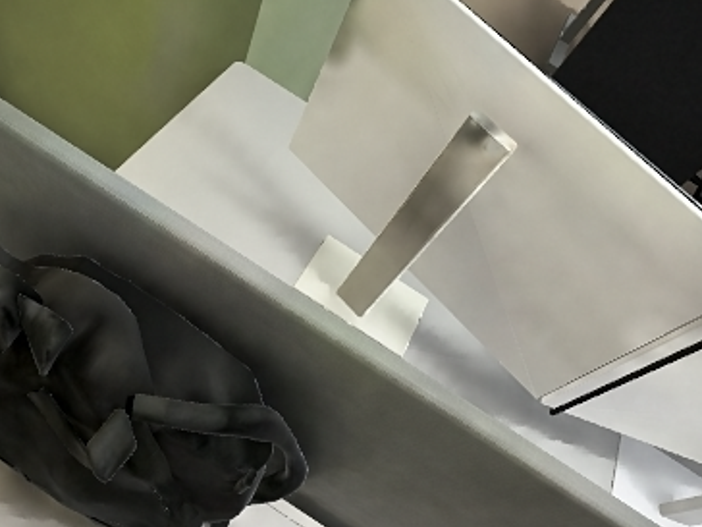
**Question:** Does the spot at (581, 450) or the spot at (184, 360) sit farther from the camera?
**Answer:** The spot at (581, 450)

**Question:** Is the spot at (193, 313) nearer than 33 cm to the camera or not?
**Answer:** No

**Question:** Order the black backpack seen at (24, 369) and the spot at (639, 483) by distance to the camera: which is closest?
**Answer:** The black backpack seen at (24, 369)

